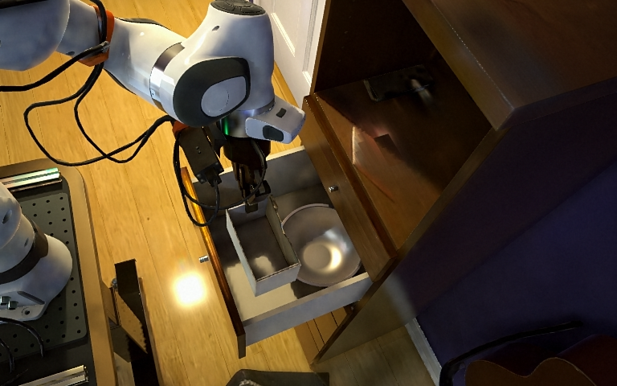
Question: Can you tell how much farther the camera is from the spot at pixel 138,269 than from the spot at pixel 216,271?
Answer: 96.4 cm, approximately.

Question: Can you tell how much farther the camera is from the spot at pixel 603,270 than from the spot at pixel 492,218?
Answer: 13.3 cm, approximately.

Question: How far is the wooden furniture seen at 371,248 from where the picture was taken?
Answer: 80.1 cm or so.

